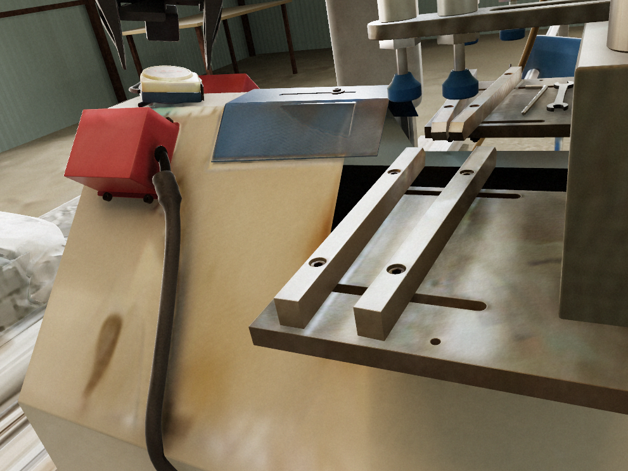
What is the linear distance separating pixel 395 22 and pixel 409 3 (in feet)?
0.051

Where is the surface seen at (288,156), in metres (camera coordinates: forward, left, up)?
(0.515, 0.024, 0.077)

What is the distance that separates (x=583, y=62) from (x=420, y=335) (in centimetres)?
15.1

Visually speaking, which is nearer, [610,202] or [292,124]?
[610,202]

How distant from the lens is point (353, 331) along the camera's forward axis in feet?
0.949

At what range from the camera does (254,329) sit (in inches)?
12.18

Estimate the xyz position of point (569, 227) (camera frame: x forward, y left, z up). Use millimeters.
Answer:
(244, -122, 4)

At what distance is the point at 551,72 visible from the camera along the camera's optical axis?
918mm

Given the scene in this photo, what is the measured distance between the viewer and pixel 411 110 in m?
0.584

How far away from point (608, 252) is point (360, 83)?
2.828ft

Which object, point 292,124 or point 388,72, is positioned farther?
point 388,72

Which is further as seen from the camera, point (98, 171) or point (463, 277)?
point (98, 171)

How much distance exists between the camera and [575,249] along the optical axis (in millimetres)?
247

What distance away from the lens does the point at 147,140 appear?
1.795ft

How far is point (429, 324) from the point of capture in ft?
0.930

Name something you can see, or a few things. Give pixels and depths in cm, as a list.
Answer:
- tape measure [182, 82]: 58.7 cm

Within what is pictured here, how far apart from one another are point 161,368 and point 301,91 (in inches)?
12.49

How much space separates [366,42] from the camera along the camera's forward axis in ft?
3.292
